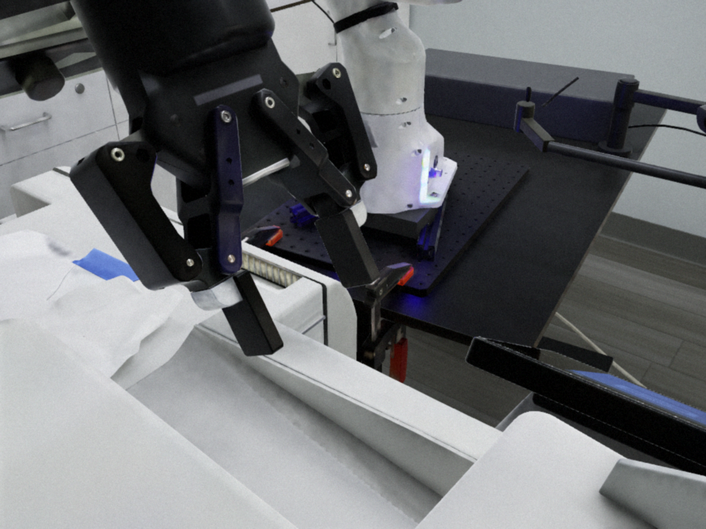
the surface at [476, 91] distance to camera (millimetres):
1425
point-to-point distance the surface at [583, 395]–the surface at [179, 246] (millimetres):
195
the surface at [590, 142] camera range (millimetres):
1359
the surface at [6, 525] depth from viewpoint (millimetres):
170
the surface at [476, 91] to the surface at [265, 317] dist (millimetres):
1231
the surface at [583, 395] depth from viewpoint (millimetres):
324
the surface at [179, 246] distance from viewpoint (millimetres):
264
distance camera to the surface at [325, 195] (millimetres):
332
